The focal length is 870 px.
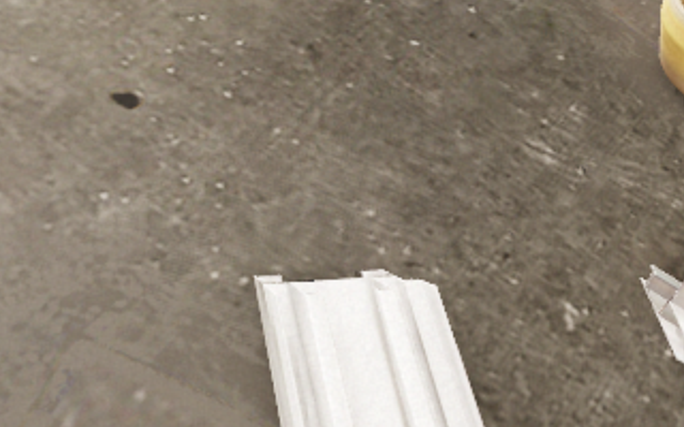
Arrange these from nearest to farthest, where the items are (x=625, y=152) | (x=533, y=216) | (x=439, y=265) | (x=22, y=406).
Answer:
(x=22, y=406) → (x=439, y=265) → (x=533, y=216) → (x=625, y=152)

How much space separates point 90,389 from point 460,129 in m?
0.265

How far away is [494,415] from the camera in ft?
1.298

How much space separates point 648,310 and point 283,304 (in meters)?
0.193

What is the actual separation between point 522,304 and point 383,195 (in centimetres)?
9.2

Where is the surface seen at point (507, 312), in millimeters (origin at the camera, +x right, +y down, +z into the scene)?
(82, 49, 435)

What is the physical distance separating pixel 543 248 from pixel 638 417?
10.0cm

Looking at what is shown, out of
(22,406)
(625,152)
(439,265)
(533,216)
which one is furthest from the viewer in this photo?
(625,152)

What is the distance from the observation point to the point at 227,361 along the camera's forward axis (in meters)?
0.385

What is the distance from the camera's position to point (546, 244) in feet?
1.542

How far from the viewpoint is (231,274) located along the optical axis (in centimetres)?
41.7

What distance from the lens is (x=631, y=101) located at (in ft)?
1.848

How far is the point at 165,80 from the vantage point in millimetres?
495

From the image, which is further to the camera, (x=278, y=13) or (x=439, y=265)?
(x=278, y=13)

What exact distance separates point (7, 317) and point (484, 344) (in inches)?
8.75

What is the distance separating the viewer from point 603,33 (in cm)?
60.6

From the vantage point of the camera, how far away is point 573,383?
0.416m

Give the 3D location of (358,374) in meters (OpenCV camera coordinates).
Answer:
(0.007, 0.070, 0.375)

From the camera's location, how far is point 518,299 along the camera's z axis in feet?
1.449

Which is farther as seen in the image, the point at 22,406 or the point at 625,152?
the point at 625,152

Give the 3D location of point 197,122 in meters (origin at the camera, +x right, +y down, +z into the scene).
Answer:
(-0.080, -0.050, 0.478)

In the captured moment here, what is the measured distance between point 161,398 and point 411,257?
149 mm
